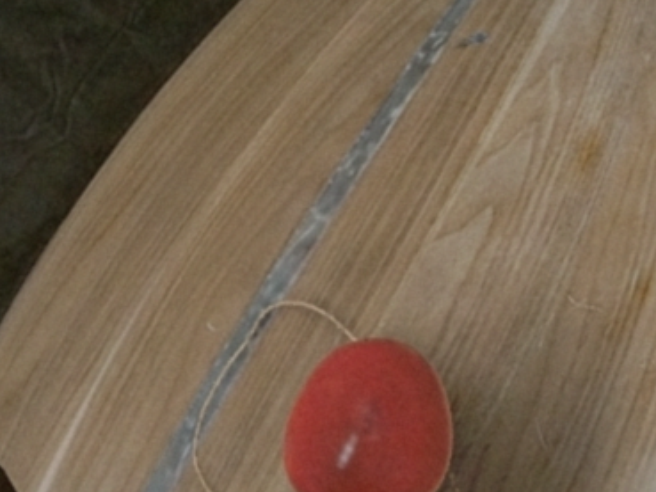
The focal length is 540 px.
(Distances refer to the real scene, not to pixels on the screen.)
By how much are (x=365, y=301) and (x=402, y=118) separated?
13.9 cm

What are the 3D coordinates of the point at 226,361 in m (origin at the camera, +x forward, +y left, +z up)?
(0.325, 0.063, -0.070)

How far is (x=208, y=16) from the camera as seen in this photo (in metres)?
0.534

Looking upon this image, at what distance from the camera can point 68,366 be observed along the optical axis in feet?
1.252

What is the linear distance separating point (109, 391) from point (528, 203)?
0.999 ft

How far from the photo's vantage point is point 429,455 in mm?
206

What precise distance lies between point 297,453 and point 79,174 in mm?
386

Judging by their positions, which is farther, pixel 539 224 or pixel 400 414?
pixel 539 224

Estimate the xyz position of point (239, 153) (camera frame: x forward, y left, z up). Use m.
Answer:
(0.416, 0.070, 0.072)

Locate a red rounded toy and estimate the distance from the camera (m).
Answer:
(365,457), 0.196 m

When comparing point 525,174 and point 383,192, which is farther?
point 383,192

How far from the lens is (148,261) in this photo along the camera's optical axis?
398 millimetres

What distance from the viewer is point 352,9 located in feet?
1.517

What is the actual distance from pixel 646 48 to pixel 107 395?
0.454m

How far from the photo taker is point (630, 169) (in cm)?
28.2

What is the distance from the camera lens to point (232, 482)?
0.283m

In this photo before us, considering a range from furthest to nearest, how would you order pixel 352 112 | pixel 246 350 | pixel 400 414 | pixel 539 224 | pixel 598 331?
pixel 352 112 → pixel 246 350 → pixel 539 224 → pixel 598 331 → pixel 400 414

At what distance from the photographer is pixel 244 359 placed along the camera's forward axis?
0.320m
